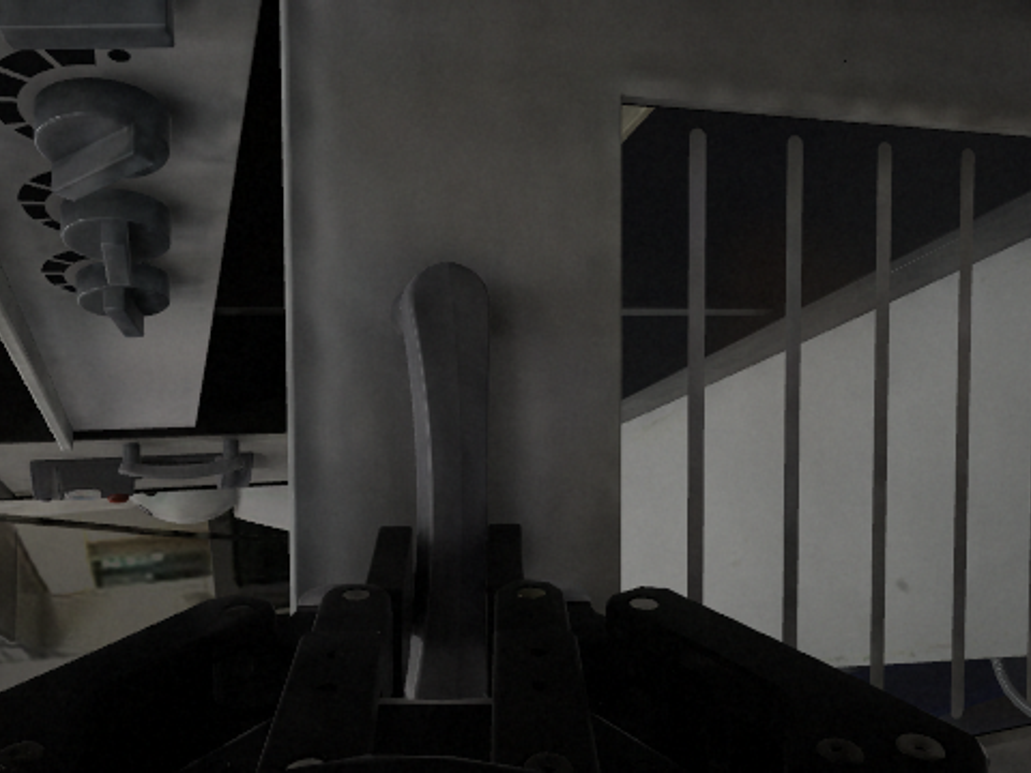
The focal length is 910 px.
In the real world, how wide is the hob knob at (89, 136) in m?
~0.04 m
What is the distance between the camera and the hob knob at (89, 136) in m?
~0.27 m
